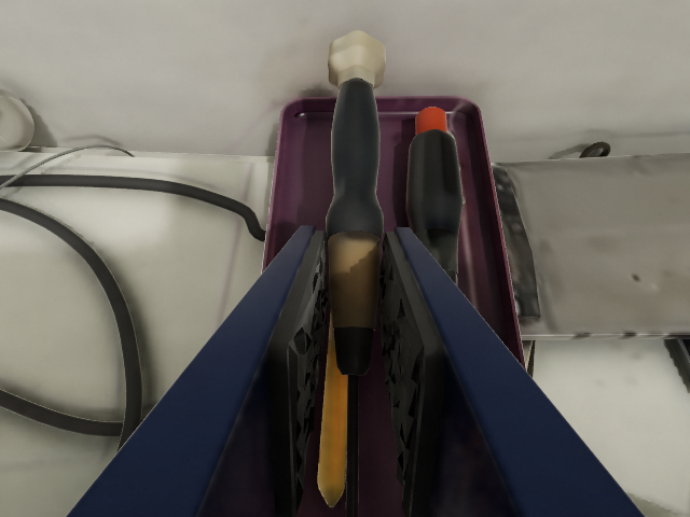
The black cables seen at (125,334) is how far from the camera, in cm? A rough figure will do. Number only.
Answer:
12
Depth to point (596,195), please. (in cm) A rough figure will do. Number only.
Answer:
13
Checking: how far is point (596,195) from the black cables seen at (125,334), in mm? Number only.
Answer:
171
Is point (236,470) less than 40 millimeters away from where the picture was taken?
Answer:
Yes.
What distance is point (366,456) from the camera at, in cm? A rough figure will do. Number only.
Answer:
9
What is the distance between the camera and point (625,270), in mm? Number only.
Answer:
120
